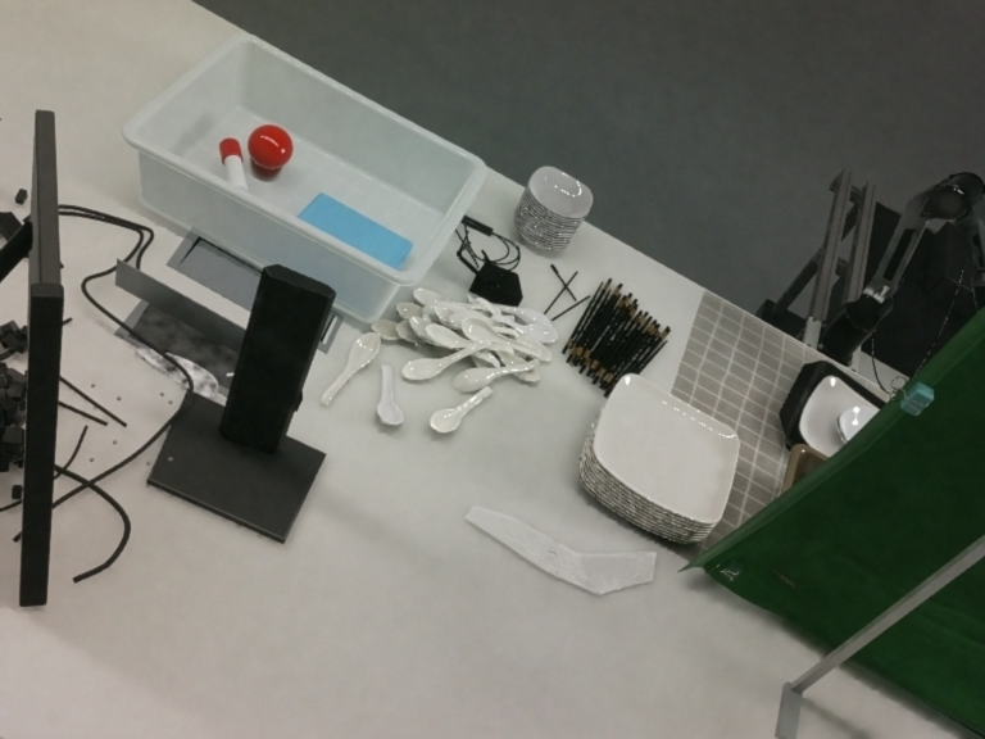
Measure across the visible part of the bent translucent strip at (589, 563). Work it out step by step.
Actual size ≈ 25.2 cm
Edges: (496, 538), (652, 580)
Size in pixels = √((652 - 496)² + (580 - 538)²) = 162 px
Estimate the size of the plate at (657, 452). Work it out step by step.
Actual size ≈ 23.8 cm
Edges: (601, 414), (730, 487)
Size in pixels = √((730 - 601)² + (487 - 414)²) = 148 px
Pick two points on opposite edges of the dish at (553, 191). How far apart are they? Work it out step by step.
Actual size ≈ 12.6 cm
Edges: (531, 176), (588, 211)
Size in pixels = √((588 - 531)² + (211 - 176)²) = 67 px
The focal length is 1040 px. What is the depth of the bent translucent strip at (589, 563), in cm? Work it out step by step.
Depth = focal length · actual size / size in pixels = 1040 · 25.2 / 162 = 161.8 cm
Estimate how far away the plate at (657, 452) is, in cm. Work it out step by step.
Depth = focal length · actual size / size in pixels = 1040 · 23.8 / 148 = 167.2 cm
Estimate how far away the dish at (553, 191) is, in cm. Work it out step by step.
Depth = focal length · actual size / size in pixels = 1040 · 12.6 / 67 = 195.6 cm
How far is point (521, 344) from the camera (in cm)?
176.2
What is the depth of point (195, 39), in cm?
204.8
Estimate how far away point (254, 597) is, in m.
1.329
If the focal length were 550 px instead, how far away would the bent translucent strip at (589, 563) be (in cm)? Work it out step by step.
Depth = focal length · actual size / size in pixels = 550 · 25.2 / 162 = 85.6 cm
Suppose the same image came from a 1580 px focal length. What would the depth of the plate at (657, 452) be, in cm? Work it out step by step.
Depth = focal length · actual size / size in pixels = 1580 · 23.8 / 148 = 254.1 cm
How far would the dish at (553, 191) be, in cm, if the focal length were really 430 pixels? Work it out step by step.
Depth = focal length · actual size / size in pixels = 430 · 12.6 / 67 = 80.9 cm
